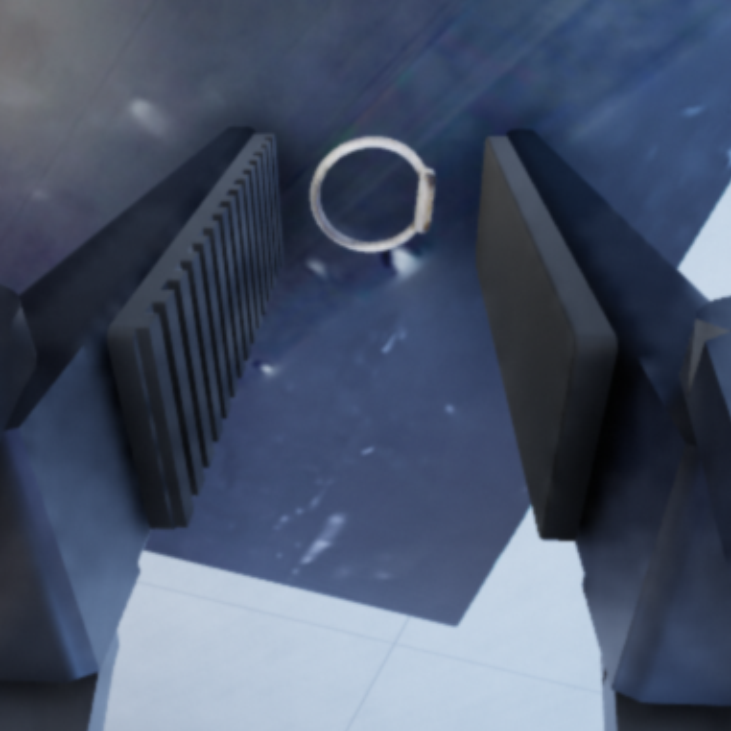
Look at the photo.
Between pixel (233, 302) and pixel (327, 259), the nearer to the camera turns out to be pixel (233, 302).
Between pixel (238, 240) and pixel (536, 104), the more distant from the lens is pixel (536, 104).
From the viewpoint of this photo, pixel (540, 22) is 99 mm away.
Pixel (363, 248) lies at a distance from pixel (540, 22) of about 41 mm.
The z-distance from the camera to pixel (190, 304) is 62 mm.
